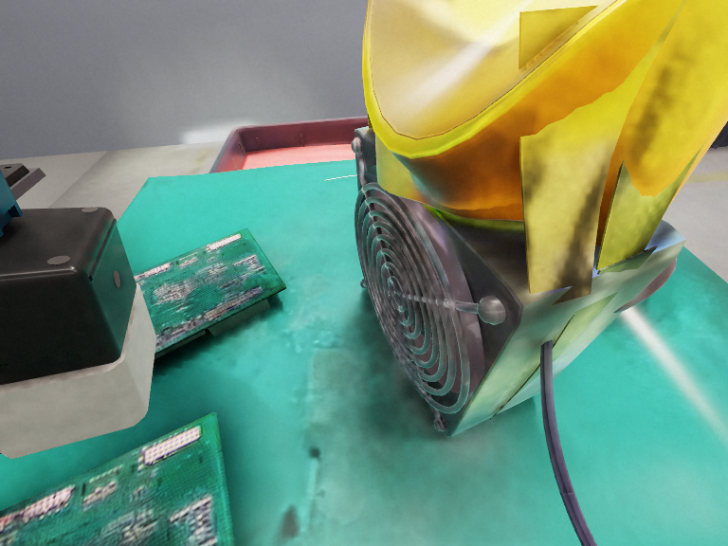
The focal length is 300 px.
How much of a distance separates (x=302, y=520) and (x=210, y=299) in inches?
5.88

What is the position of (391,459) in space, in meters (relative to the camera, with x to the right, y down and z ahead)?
(0.015, 0.100, 0.163)

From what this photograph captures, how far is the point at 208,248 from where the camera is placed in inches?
10.14

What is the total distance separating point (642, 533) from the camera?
0.138 meters

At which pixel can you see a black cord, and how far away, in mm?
(566, 491), 80 mm

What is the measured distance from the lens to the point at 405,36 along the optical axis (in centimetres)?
7.2

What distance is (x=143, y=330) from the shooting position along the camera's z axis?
8.3 cm

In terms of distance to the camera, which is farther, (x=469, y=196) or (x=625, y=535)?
(x=625, y=535)

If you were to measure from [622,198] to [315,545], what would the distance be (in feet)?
0.595

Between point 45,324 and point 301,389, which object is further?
point 301,389

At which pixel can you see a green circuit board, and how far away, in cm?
[178, 297], 22.3 cm

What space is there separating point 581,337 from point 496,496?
0.305 feet

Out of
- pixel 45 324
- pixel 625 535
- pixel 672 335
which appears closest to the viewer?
pixel 45 324

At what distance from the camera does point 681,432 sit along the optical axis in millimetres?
164

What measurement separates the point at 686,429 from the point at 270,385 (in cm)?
23.7

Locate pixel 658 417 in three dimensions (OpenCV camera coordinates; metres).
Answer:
(0.165, 0.081, 0.170)

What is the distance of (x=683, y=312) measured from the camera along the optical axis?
19.6 centimetres

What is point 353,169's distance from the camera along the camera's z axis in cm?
37.0

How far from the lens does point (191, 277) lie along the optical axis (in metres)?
0.236
